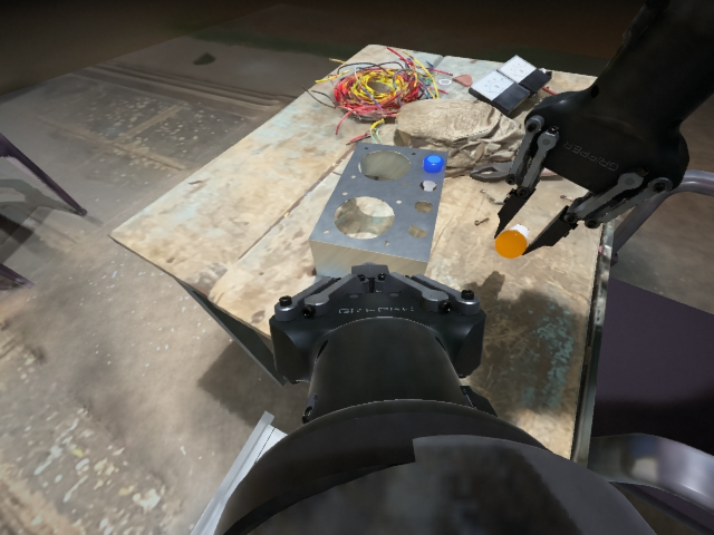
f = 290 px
Tell me how far it is between the spot at (667, 167) and the orange capped indicator lamp located at (515, 241). (in centimetres) A rough figure will do. Answer: 11
What's the camera's distance to the spot at (162, 230) in centimetres? A rough figure will do. Answer: 44
distance camera the ammeter located at (515, 71)
(in centimetres) A rough figure will do. Answer: 58
How far from the spot at (258, 382) is the voltmeter located at (493, 86) in centimetres? A rough figure will do. Answer: 106
How far off is the spot at (666, 330) from the ammeter located at (515, 71) in centimetres? A rough figure will do. Answer: 62
